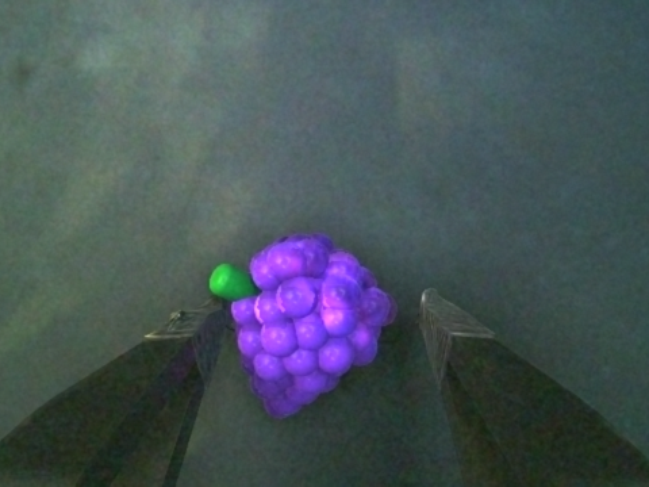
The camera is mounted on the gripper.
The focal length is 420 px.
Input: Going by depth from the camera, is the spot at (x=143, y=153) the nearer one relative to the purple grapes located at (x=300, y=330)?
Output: no
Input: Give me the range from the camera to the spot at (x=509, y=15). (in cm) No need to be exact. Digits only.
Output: 16
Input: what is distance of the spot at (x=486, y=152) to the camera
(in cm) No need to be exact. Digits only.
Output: 16
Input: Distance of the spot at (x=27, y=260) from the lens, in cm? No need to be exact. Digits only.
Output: 16
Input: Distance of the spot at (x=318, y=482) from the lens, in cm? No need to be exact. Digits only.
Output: 17
